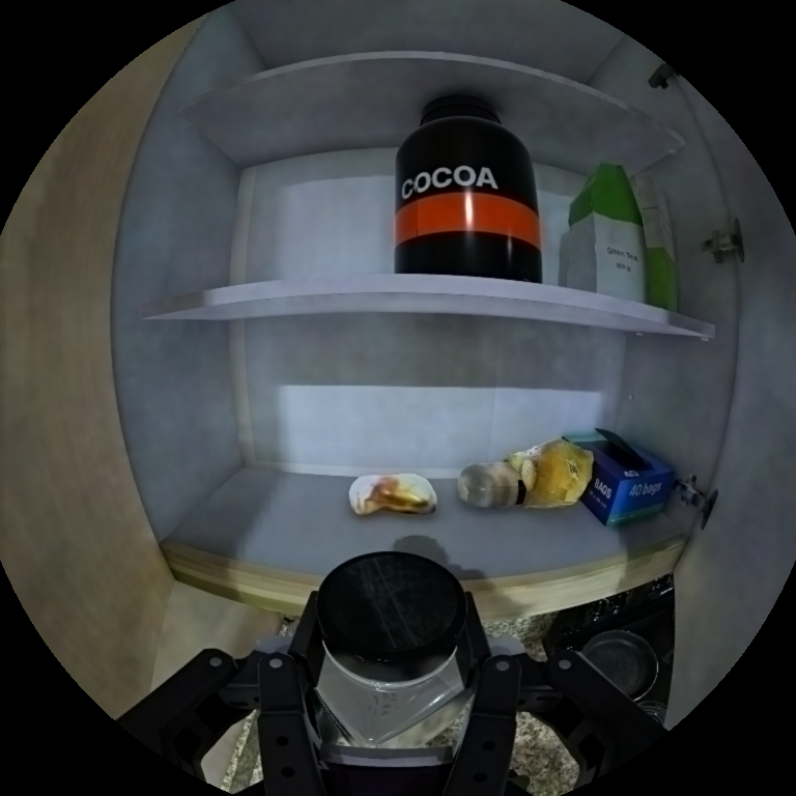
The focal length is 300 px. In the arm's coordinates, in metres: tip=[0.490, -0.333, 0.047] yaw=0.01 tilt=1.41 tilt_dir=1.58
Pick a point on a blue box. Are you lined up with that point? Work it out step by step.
Blue box: at (636, 475)
Where the gripper would land if lowered straight down: (392, 687)
Gap right in the picture ~ 0.358 m
Gap up in the picture ~ 0.212 m
Picture right, in the arm's axes = (cos(yaw), sin(yaw)) = (cos(0.01), sin(0.01)) = (1.000, 0.010)
Picture up, in the arm's axes = (-sin(yaw), cos(yaw)) = (-0.010, 1.000)
Move = gap right * picture right + gap up * picture up = 0.358 * (1.000, 0.010) + 0.212 * (-0.010, 1.000) = (0.356, 0.216) m
Goal = tip + move = (0.490, -0.333) + (0.356, 0.216) = (0.846, -0.117) m
Distance to move = sqrt(0.356**2 + 0.216**2) = 0.416 m
Lined up (within 0.02 m)? 0.416 >= 0.02, so no
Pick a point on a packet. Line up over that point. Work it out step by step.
Packet: at (415, 501)
Where the gripper would land if lowered straight down: (392, 687)
Gap right in the picture ~ 0.029 m
Gap up in the picture ~ 0.280 m
Picture right, in the arm's axes = (cos(yaw), sin(yaw)) = (cos(0.01), sin(0.01)) = (1.000, 0.010)
Picture up, in the arm's axes = (-sin(yaw), cos(yaw)) = (-0.010, 1.000)
Move = gap right * picture right + gap up * picture up = 0.029 * (1.000, 0.010) + 0.280 * (-0.010, 1.000) = (0.026, 0.280) m
Goal = tip + move = (0.490, -0.333) + (0.026, 0.280) = (0.516, -0.053) m
Distance to move = sqrt(0.026**2 + 0.280**2) = 0.281 m
Lined up already (within 0.02 m)? 0.281 >= 0.02, so no
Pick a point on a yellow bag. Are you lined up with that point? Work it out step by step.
Yellow bag: at (570, 473)
Where the gripper would land if lowered straight down: (392, 687)
Gap right in the picture ~ 0.247 m
Gap up in the picture ~ 0.245 m
Picture right, in the arm's axes = (cos(yaw), sin(yaw)) = (cos(0.01), sin(0.01)) = (1.000, 0.010)
Picture up, in the arm's axes = (-sin(yaw), cos(yaw)) = (-0.010, 1.000)
Move = gap right * picture right + gap up * picture up = 0.247 * (1.000, 0.010) + 0.245 * (-0.010, 1.000) = (0.245, 0.247) m
Goal = tip + move = (0.490, -0.333) + (0.245, 0.247) = (0.735, -0.086) m
Distance to move = sqrt(0.245**2 + 0.247**2) = 0.348 m
Lined up (within 0.02 m)? 0.348 >= 0.02, so no
